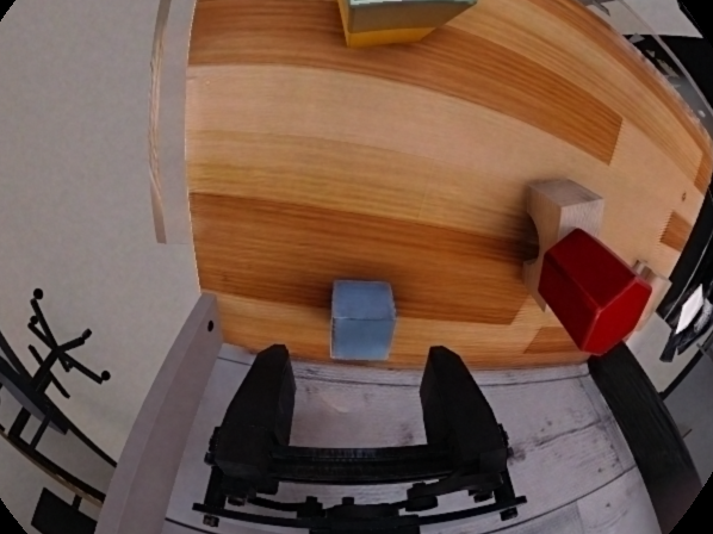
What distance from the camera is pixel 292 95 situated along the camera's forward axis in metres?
0.102

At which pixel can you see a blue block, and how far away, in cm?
(377, 317), 12.9 cm

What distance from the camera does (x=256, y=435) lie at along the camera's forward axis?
71mm

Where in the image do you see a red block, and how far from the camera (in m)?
(608,299), 0.075 m

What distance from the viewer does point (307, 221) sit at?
0.133 m

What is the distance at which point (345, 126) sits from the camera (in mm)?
111

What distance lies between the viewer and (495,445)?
69 millimetres

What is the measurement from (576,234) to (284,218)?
0.440 ft

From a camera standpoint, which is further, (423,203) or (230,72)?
(423,203)

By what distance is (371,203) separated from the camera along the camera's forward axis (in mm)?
130

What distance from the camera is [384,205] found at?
0.130m

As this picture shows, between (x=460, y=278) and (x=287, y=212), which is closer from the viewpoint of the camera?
(x=287, y=212)

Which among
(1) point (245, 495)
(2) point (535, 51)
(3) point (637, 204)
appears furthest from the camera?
(3) point (637, 204)

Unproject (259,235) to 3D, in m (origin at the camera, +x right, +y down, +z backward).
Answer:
(-0.048, -0.015, -0.137)

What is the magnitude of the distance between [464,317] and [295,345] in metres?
0.108

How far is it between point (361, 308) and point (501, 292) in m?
0.090

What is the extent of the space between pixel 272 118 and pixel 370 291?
0.305ft

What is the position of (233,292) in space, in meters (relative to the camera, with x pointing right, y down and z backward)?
(-0.070, 0.015, -0.155)

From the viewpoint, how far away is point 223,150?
0.370 ft
